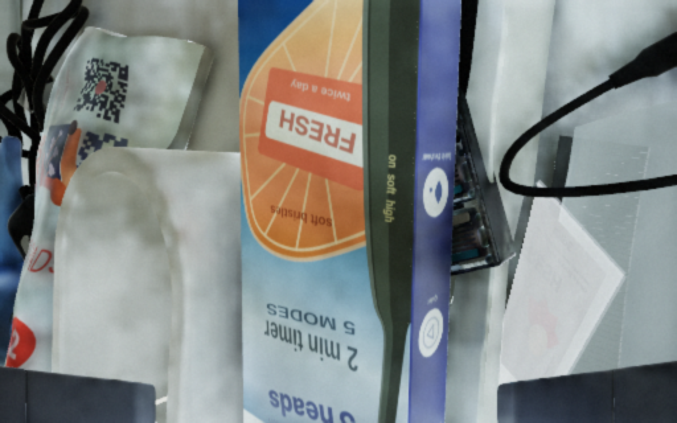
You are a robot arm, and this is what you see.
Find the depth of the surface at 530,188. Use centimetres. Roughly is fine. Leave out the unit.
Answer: 16
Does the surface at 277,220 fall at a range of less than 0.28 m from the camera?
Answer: yes
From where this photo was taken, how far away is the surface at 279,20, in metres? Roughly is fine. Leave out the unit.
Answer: 0.19
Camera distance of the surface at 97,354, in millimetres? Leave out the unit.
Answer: 308
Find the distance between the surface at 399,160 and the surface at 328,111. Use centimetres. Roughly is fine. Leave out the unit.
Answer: 3
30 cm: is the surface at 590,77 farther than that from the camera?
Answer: no
